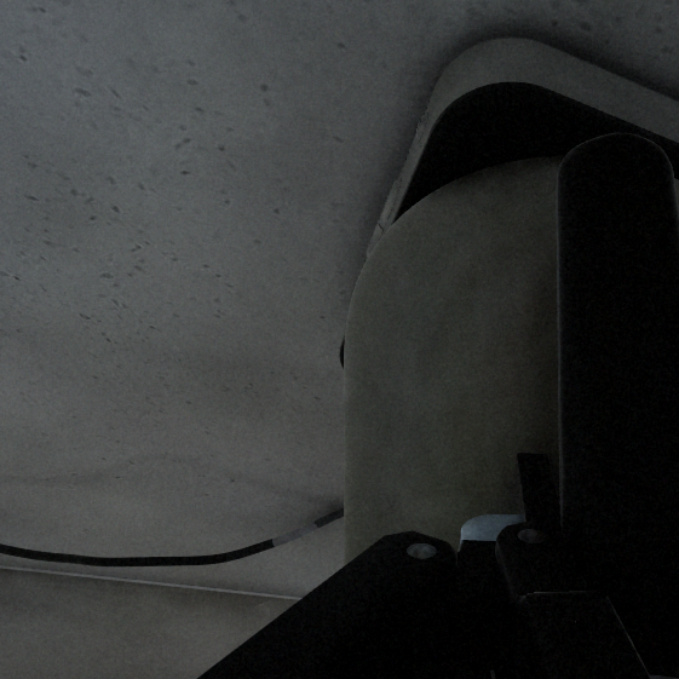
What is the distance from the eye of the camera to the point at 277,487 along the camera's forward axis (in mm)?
518

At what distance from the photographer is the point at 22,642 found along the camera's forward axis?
0.655 m

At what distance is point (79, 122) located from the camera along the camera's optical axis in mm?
310

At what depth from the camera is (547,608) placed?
8.9 centimetres

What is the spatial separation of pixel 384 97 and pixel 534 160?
75 mm

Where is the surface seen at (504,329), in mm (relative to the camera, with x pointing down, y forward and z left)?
(-2, 190, -44)

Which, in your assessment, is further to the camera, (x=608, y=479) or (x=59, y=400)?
(x=59, y=400)

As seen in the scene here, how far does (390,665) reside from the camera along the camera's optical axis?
114 mm

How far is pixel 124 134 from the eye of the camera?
1.018 ft

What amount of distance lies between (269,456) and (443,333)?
1.008 feet

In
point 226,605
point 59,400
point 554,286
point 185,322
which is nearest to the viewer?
point 554,286

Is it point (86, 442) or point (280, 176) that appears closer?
point (280, 176)

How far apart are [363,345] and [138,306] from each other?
0.191 metres

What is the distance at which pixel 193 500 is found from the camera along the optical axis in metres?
0.551

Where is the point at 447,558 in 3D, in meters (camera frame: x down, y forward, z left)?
(0.034, 0.110, -0.017)

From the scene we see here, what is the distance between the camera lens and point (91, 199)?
0.339m

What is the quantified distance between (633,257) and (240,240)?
0.746 ft

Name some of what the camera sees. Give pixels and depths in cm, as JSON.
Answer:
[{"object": "black power cord", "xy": [304, 529], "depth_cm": 53.2}]
